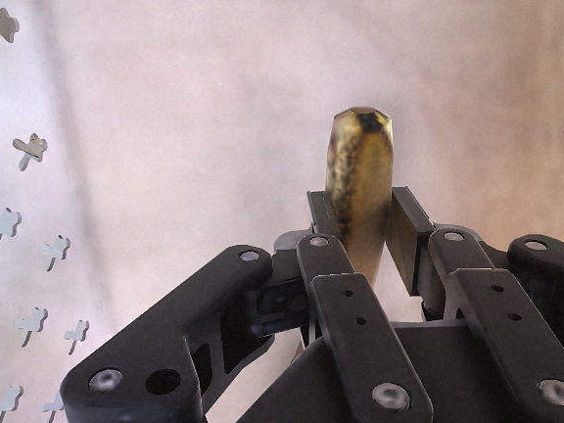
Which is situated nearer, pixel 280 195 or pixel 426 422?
pixel 426 422

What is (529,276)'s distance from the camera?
0.12 m

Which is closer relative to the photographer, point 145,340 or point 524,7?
point 145,340

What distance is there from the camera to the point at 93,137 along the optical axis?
22.6 centimetres

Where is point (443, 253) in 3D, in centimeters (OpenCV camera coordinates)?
(3.9, 1.0, 11.7)

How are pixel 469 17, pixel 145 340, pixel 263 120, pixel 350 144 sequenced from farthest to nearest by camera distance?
pixel 263 120
pixel 469 17
pixel 350 144
pixel 145 340

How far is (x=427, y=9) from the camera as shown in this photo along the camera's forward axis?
17.2 centimetres

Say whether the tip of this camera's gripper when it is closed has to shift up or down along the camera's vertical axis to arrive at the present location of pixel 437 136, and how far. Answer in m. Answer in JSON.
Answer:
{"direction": "up", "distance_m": 0.031}

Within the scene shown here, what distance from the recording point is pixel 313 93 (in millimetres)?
194

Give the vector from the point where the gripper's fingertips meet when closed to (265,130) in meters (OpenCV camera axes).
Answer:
(-0.033, -0.036, 0.034)

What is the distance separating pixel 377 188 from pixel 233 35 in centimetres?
8.9

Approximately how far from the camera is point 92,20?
0.662ft

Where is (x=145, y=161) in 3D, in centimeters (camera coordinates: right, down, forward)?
(-6.5, -2.4, 22.5)

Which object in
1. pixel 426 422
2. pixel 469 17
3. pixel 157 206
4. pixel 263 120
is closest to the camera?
pixel 426 422

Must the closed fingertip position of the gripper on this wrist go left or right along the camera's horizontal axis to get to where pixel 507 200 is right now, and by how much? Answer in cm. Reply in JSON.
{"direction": "right", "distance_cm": 6.4}

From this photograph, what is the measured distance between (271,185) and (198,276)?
109 millimetres

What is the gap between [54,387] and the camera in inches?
9.37

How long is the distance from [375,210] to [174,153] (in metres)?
0.11

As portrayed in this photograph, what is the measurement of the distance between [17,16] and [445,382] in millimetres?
208

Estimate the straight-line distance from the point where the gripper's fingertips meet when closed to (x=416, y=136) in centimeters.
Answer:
4.7

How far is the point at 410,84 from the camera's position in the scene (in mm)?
184

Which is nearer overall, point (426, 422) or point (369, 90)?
point (426, 422)

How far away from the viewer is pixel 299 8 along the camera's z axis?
0.18 m

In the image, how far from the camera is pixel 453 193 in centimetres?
19.8

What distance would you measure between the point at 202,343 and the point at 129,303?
181 mm

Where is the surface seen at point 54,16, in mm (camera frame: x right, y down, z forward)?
(-99, -85, 205)

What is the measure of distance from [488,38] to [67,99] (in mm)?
181
